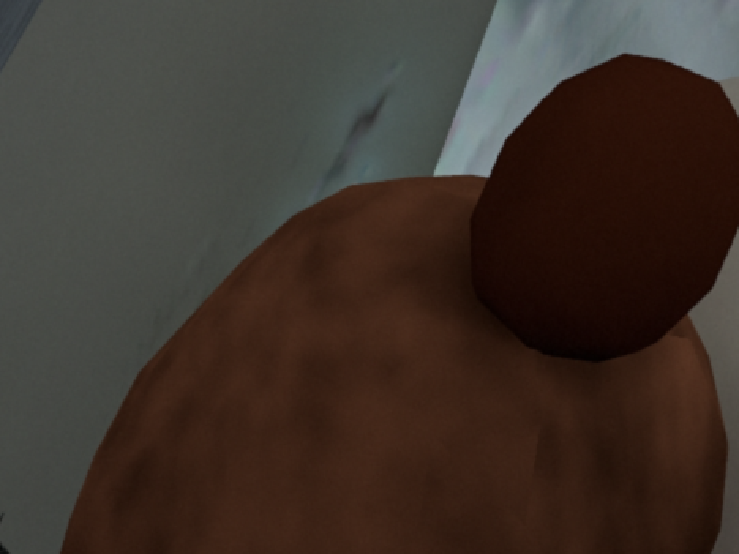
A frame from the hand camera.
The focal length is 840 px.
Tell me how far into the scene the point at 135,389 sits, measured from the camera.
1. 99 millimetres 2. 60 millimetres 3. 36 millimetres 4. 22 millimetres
1
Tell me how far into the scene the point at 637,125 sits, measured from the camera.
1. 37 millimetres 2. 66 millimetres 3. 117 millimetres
2
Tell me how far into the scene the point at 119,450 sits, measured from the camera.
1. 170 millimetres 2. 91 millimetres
2
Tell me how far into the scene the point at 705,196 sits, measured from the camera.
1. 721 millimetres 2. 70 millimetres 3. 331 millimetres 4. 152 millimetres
2
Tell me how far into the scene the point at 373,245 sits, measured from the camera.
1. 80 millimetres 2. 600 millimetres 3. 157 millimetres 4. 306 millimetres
1
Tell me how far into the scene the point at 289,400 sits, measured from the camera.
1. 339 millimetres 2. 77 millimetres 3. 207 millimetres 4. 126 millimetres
2
